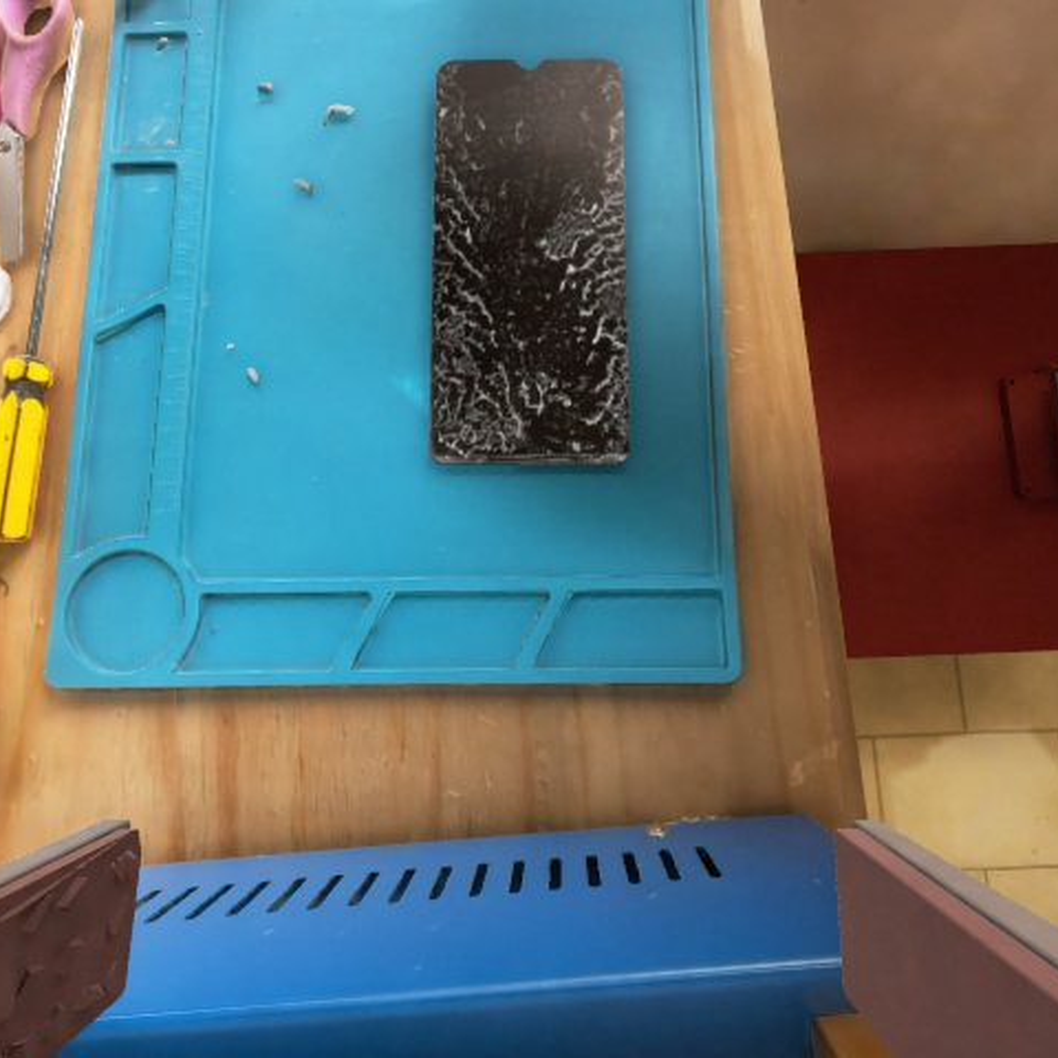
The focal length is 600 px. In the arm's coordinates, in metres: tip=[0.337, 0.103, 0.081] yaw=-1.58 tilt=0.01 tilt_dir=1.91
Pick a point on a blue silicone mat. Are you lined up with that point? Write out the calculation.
Blue silicone mat: at (192, 203)
Spot straight below the gripper: (535, 718)
Gap right in the image ≈ -0.133 m
Gap up in the image ≈ 0.192 m
Image right, in the arm's axes = (cos(yaw), sin(yaw)) = (cos(-1.58), sin(-1.58)) = (-0.009, -1.000)
Image up, in the arm's axes = (-sin(yaw), cos(yaw)) = (1.000, -0.009)
Move = gap right · image right + gap up · image up = -0.133 · (-0.009, -1.000) + 0.192 · (1.000, -0.009) = (0.193, 0.131) m
New position = tip + move = (0.337, 0.103) + (0.193, 0.131) = (0.530, 0.234) m
Distance to move = √(0.193² + 0.131²) = 0.233 m
Lined up (within 0.02 m)? 0.233 ≥ 0.02, so no
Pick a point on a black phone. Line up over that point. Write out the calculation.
Black phone: at (547, 329)
Spot straight below the gripper: (535, 718)
Gap right in the image ≈ 0.004 m
Gap up in the image ≈ 0.140 m
Image right, in the arm's axes = (cos(yaw), sin(yaw)) = (cos(-1.58), sin(-1.58)) = (-0.009, -1.000)
Image up, in the arm's axes = (-sin(yaw), cos(yaw)) = (1.000, -0.009)
Move = gap right · image right + gap up · image up = 0.004 · (-0.009, -1.000) + 0.140 · (1.000, -0.009) = (0.140, -0.005) m
New position = tip + move = (0.337, 0.103) + (0.140, -0.005) = (0.477, 0.098) m
Distance to move = √(0.140² + (-0.005)²) = 0.140 m
Lined up before moving (within 0.02 m)? 0.140 ≥ 0.02, so no
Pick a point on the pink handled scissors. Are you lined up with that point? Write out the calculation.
Pink handled scissors: at (12, 91)
Spot straight below the gripper: (535, 718)
Gap right in the image ≈ -0.206 m
Gap up in the image ≈ 0.238 m
Image right, in the arm's axes = (cos(yaw), sin(yaw)) = (cos(-1.58), sin(-1.58)) = (-0.009, -1.000)
Image up, in the arm's axes = (-sin(yaw), cos(yaw)) = (1.000, -0.009)
Move = gap right · image right + gap up · image up = -0.206 · (-0.009, -1.000) + 0.238 · (1.000, -0.009) = (0.240, 0.204) m
New position = tip + move = (0.337, 0.103) + (0.240, 0.204) = (0.577, 0.307) m
Distance to move = √(0.240² + 0.204²) = 0.315 m
Lined up (within 0.02 m)? 0.315 ≥ 0.02, so no
